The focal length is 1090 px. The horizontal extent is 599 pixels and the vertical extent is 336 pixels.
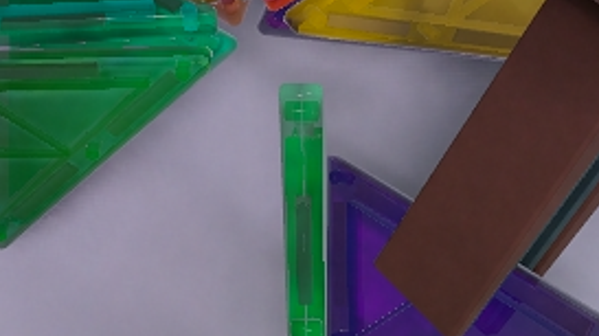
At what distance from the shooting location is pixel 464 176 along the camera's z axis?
19.3 cm

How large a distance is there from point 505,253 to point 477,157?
0.057 ft

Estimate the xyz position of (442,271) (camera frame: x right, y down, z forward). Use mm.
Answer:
(26, 18, 196)

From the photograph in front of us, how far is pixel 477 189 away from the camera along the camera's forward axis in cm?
19.2

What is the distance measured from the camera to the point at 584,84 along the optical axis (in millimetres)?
179

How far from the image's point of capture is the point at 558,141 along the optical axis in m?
0.18

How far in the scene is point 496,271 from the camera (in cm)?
18.9

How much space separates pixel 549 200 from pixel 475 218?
1.4 cm

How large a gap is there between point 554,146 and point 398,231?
0.114 ft

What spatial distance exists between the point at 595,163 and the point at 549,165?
0.049 ft

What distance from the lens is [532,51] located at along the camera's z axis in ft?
0.61

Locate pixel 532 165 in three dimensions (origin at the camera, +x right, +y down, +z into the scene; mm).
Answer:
(40, 0, 185)

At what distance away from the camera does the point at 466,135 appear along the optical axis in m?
0.19

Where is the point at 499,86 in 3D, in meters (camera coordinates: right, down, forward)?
(0.035, -0.014, 0.189)

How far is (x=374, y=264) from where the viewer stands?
205 millimetres

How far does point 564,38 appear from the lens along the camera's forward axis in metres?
0.18

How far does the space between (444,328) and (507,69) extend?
4.7cm
